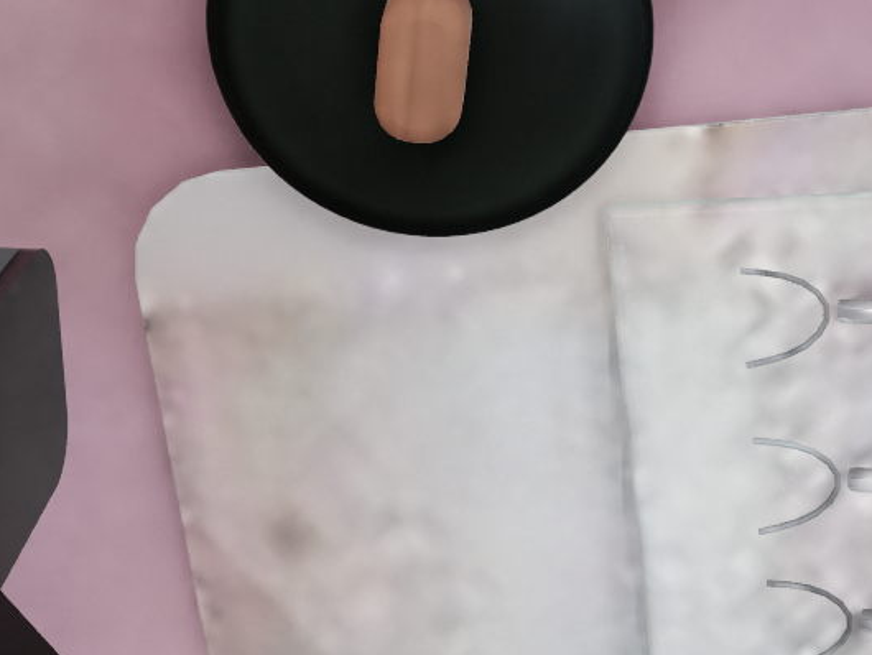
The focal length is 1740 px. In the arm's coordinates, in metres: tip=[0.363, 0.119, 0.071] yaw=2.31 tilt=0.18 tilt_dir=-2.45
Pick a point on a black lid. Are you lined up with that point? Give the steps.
Black lid: at (422, 0)
Going straight down, the gripper lands at: (548, 179)
Gap right in the image ≈ -0.017 m
Gap up in the image ≈ 0.025 m
Image right, in the arm's axes = (cos(yaw), sin(yaw)) = (cos(2.31), sin(2.31)) = (-0.674, 0.739)
Image up, in the arm's axes = (-sin(yaw), cos(yaw)) = (-0.739, -0.674)
Move = gap right × image right + gap up × image up = -0.017 × (-0.674, 0.739) + 0.025 × (-0.739, -0.674) = (-0.007, -0.029) m
Target = tip + move = (0.363, 0.119) + (-0.007, -0.029) = (0.356, 0.090) m
Distance to move = √((-0.007)² + (-0.029)²) = 0.030 m
Lined up (within 0.02 m)? 0.030 ≥ 0.02, so no
